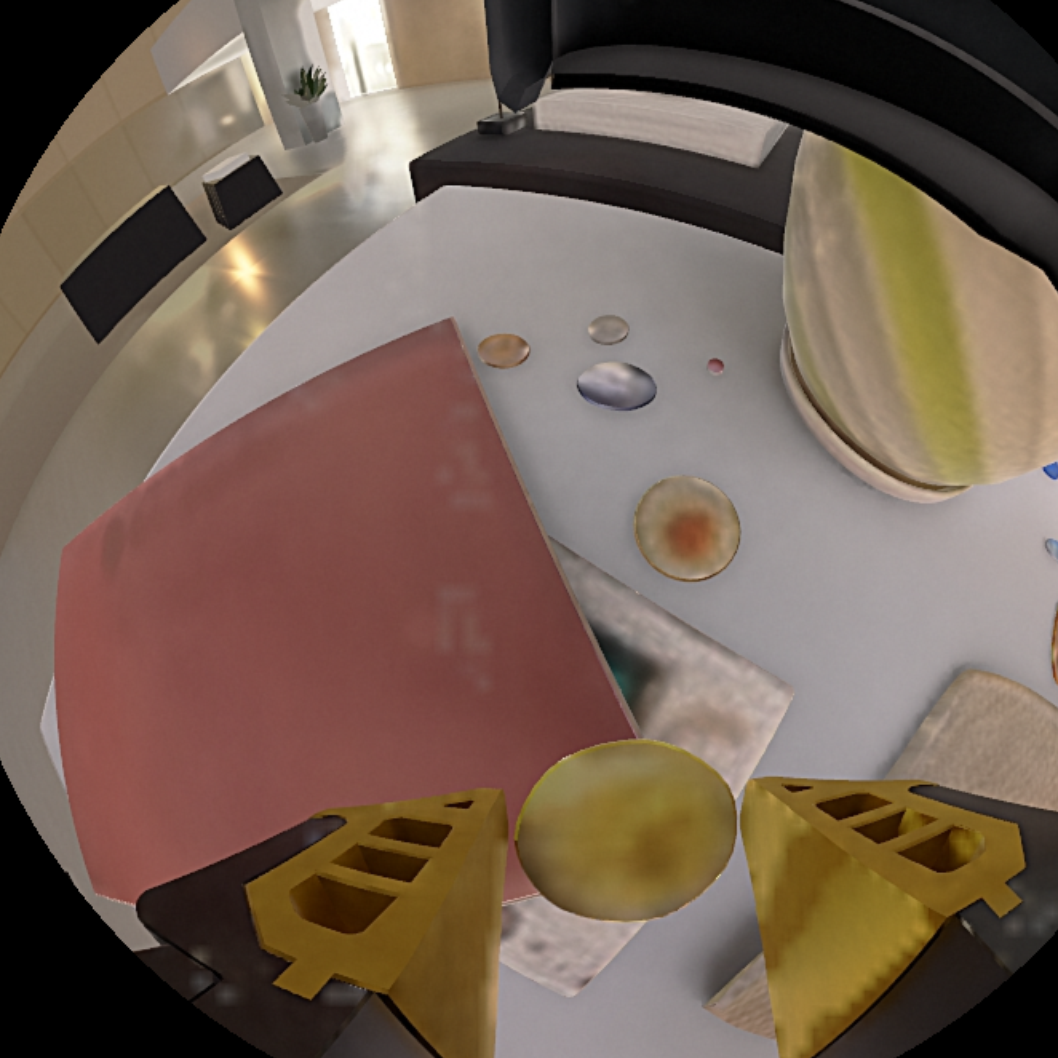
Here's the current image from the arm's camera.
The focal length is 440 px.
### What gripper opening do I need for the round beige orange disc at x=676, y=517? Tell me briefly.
The width of the round beige orange disc at x=676, y=517 is 4.6 centimeters.

